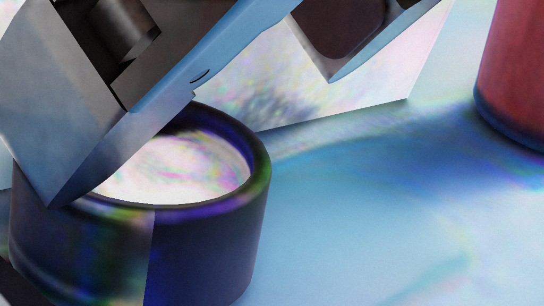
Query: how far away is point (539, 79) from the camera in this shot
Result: Point (539, 79) sits about 0.465 meters away.
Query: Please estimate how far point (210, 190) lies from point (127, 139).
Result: I'd say 0.095 meters.
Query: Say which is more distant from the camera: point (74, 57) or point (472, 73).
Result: Point (472, 73) is further away.
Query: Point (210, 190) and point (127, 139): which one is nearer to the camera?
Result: Point (127, 139) sits closer.
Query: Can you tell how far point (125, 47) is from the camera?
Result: Looks like 0.236 meters.
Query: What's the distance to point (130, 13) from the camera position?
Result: Roughly 0.232 meters from the viewpoint.
